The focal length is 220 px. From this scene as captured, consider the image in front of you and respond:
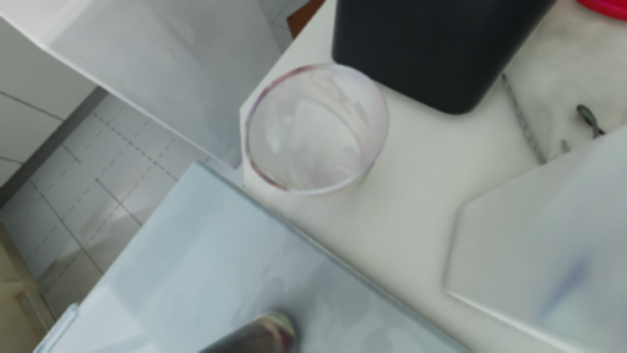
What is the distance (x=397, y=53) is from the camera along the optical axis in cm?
26.3

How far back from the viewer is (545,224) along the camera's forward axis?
116 mm

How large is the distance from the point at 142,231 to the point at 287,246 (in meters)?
0.21

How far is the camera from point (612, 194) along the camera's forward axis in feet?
0.28

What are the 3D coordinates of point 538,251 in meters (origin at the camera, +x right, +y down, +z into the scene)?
(0.116, 0.039, 0.116)

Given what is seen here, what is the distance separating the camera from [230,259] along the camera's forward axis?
0.27 meters

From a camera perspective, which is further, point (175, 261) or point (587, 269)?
point (175, 261)

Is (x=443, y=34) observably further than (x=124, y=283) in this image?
No

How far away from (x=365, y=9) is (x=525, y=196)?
238mm

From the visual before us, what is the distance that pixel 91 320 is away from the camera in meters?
0.28

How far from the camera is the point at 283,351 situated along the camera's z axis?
0.613ft

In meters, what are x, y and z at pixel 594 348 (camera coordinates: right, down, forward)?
(0.097, 0.059, 0.077)

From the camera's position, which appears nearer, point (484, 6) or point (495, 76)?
point (484, 6)

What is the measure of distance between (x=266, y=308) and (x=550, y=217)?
24.6 cm

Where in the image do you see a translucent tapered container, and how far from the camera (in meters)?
(301, 114), 0.215 meters

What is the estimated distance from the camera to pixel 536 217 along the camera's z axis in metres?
0.12

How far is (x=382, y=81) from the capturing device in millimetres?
307

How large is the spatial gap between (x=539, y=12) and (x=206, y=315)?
424mm
